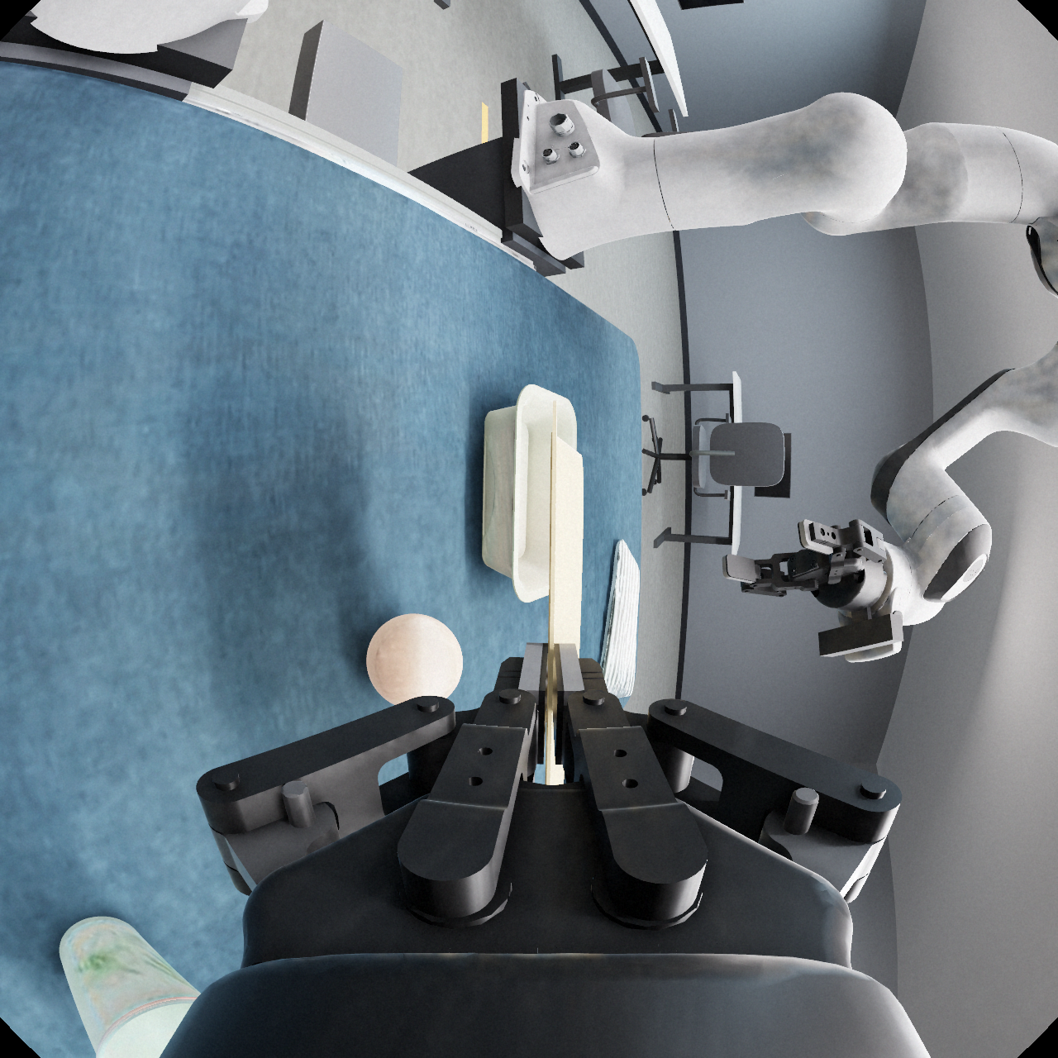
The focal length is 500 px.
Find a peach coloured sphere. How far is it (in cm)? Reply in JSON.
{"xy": [436, 652], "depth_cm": 29.2}
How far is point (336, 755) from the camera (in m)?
0.08
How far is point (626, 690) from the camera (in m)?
0.89
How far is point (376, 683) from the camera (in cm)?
29.1
